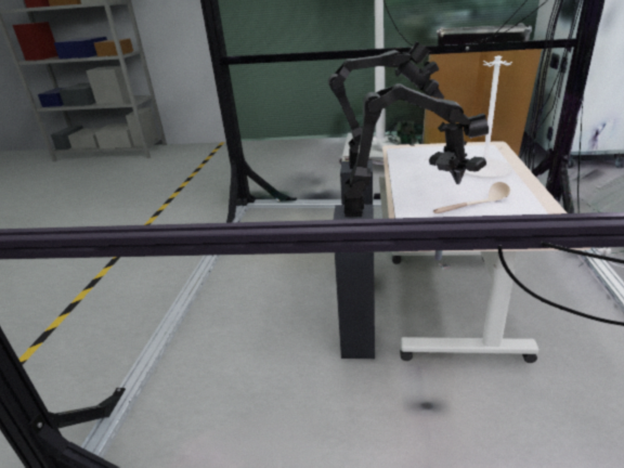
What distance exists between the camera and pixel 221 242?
73.1 centimetres

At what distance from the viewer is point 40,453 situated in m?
1.23

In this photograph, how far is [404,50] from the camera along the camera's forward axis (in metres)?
2.51

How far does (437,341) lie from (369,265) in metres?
0.45

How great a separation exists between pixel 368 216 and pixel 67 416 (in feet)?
3.81

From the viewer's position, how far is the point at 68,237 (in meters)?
0.77

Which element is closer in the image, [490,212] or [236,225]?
[236,225]

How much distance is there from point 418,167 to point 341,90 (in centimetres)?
46.4

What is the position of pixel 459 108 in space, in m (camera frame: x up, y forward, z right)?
(0.384, 1.323, 0.454)

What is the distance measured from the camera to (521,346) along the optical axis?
1658 mm

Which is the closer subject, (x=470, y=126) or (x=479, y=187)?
(x=470, y=126)

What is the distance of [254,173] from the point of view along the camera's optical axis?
9.999ft

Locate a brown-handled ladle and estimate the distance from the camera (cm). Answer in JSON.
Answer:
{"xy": [501, 190], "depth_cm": 155.3}

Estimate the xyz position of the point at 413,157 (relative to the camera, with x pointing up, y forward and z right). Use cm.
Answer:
(34.9, 197.7, 46.4)

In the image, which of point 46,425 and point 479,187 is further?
point 479,187

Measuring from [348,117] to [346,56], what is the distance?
934 millimetres

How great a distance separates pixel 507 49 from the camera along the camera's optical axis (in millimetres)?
2437

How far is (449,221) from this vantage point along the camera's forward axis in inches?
27.32
